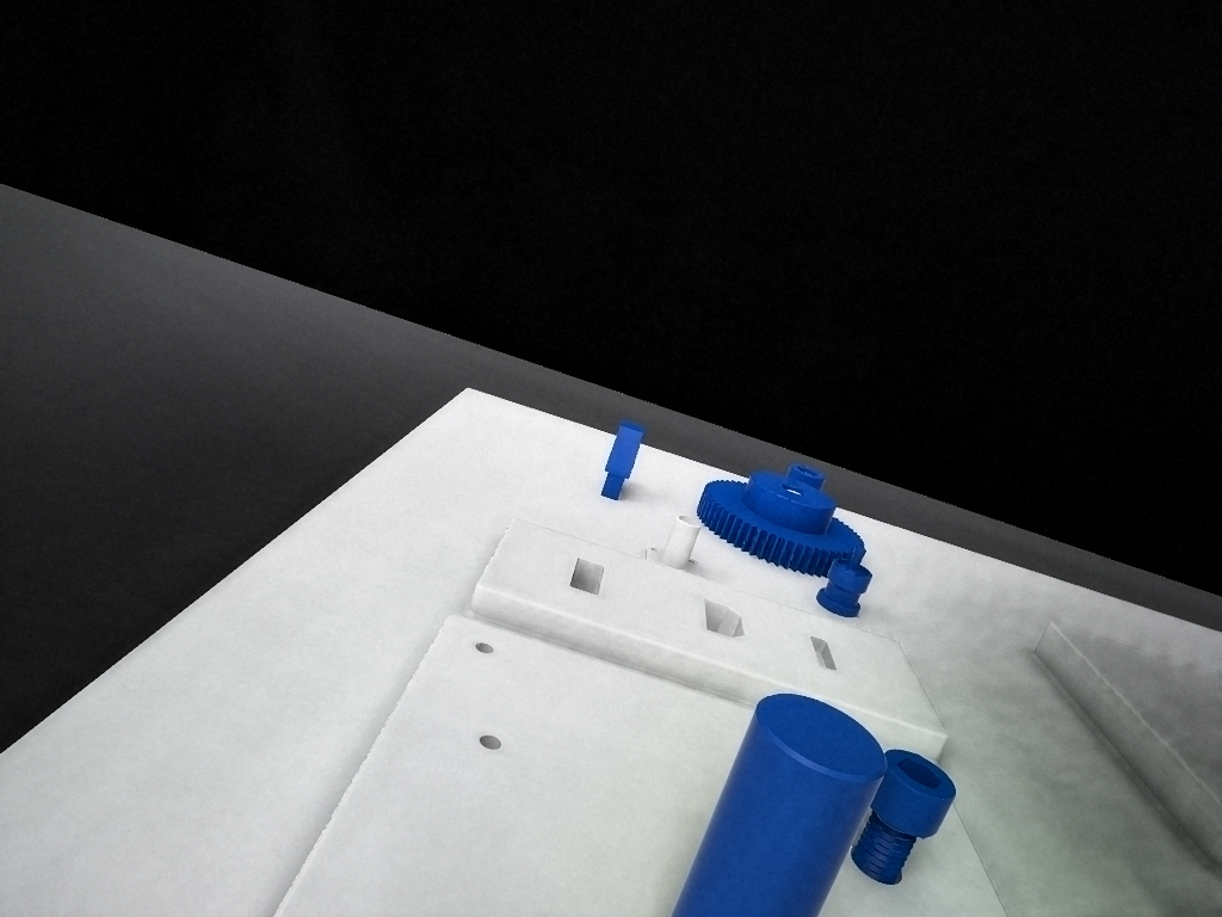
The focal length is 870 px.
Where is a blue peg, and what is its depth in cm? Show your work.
Location: (792, 797)
Edge pixels: (718, 797), (848, 850)
Apparent size = sqrt((848 - 718)^2 + (850 - 797)^2) = 140 px
Real size ≈ 1.6 cm
Depth = focal length * real size / apparent size = 870 * 1.6 / 140 = 9.9 cm
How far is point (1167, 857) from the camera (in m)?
0.20
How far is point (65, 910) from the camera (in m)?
0.11
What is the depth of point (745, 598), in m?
0.24
